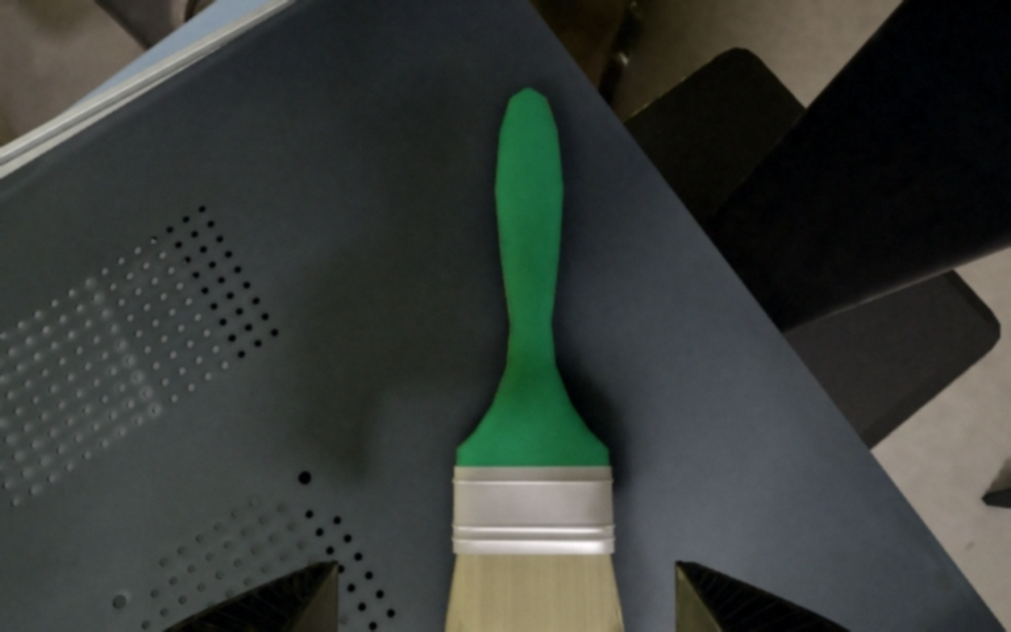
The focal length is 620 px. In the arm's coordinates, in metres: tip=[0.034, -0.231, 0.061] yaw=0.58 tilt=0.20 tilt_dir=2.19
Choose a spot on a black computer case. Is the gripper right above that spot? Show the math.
Black computer case: at (58, 131)
Where the gripper would land: (507, 558)
Offset right in the image ≈ -0.179 m
Offset up in the image ≈ 0.158 m
Image right, in the arm's axes = (cos(yaw), sin(yaw)) = (cos(0.58), sin(0.58)) = (0.836, 0.548)
Image up, in the arm's axes = (-sin(yaw), cos(yaw)) = (-0.548, 0.836)
Move = offset right × image right + offset up × image up = -0.179 × (0.836, 0.548) + 0.158 × (-0.548, 0.836) = (-0.236, 0.034) m
New position = tip + move = (0.034, -0.231) + (-0.236, 0.034) = (-0.202, -0.197) m
Distance to move = √((-0.236)² + 0.034²) = 0.238 m
Lined up (within 0.02 m)? 0.238 ≥ 0.02, so no
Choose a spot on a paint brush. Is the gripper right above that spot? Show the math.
Paint brush: at (515, 456)
Where the gripper would land: (507, 558)
Offset right in the image ≈ 0.003 m
Offset up in the image ≈ 0.032 m
Image right, in the arm's axes = (cos(yaw), sin(yaw)) = (cos(0.58), sin(0.58)) = (0.836, 0.548)
Image up, in the arm's axes = (-sin(yaw), cos(yaw)) = (-0.548, 0.836)
Move = offset right × image right + offset up × image up = 0.003 × (0.836, 0.548) + 0.032 × (-0.548, 0.836) = (-0.015, 0.028) m
New position = tip + move = (0.034, -0.231) + (-0.015, 0.028) = (0.019, -0.203) m
Distance to move = √((-0.015)² + 0.028²) = 0.032 m
Lined up (within 0.02 m)? 0.032 ≥ 0.02, so no
